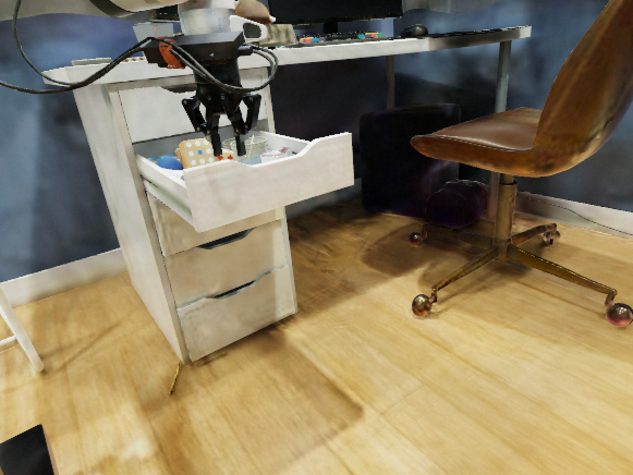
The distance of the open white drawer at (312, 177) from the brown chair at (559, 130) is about 58.6 cm.
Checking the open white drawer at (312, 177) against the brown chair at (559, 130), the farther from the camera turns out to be the brown chair.
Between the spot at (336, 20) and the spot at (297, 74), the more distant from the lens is the spot at (297, 74).
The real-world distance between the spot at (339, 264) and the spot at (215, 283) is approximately 59.8 cm.
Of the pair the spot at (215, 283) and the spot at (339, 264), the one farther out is the spot at (339, 264).
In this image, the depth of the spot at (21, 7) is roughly 118.8 cm.
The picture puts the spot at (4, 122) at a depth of 134.7 cm.
